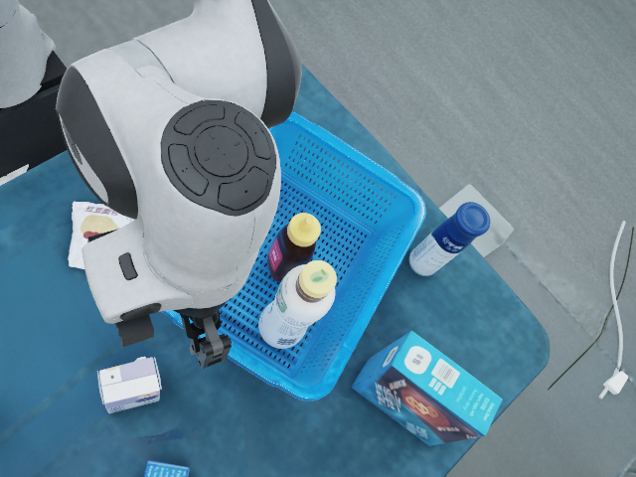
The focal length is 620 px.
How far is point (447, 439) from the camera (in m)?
0.809
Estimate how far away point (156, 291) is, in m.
0.461
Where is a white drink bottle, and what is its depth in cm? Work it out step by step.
Location: (274, 320)
Endpoints: (275, 295), (311, 324)
Size in the image = √((311 − 275)² + (324 − 295)²) = 46 px
Actual size ≈ 5.6 cm
Depth = focal length × actual size ÷ size in the image = 620 × 5.6 ÷ 46 = 75.5 cm
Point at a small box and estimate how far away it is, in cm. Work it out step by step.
Location: (133, 379)
Endpoints: (99, 392), (159, 376)
Size in the image = √((159 − 99)² + (392 − 376)²) = 62 px
Actual size ≈ 6.9 cm
Depth = focal length × actual size ÷ size in the image = 620 × 6.9 ÷ 62 = 69.0 cm
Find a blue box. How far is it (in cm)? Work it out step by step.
Location: (415, 389)
Endpoints: (375, 354), (484, 436)
Size in the image = √((484 − 375)² + (436 − 354)²) = 136 px
Actual size ≈ 17.6 cm
Depth = focal length × actual size ÷ size in the image = 620 × 17.6 ÷ 136 = 80.2 cm
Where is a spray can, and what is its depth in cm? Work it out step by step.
Location: (448, 247)
Endpoints: (425, 237), (448, 262)
Size in the image = √((448 − 425)² + (262 − 237)²) = 34 px
Actual size ≈ 4.9 cm
Depth = focal length × actual size ÷ size in the image = 620 × 4.9 ÷ 34 = 89.4 cm
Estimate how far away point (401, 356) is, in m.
0.739
